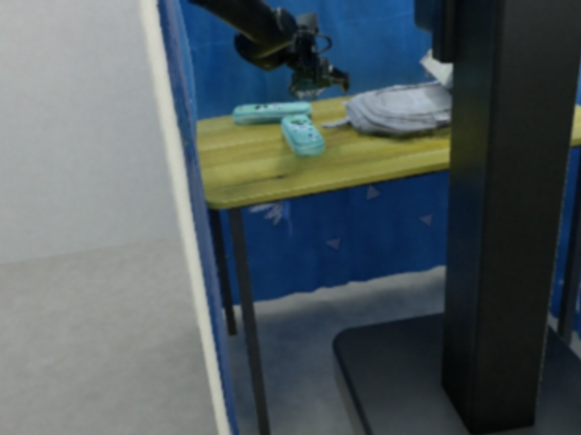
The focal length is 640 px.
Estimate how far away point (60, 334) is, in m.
2.292
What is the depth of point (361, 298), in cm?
228.6
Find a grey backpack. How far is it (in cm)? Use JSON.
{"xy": [398, 106], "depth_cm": 168.9}
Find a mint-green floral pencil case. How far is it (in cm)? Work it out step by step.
Position in the image: (304, 141)
Endpoints: (288, 143), (316, 129)
Size in pixels = sqrt((316 - 288)^2 + (143 - 129)^2) = 31 px
Actual size ≈ 7.8 cm
Distance = focal length * actual size / size in pixels = 640 * 7.8 / 31 = 161.0 cm
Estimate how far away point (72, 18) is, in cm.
241.2
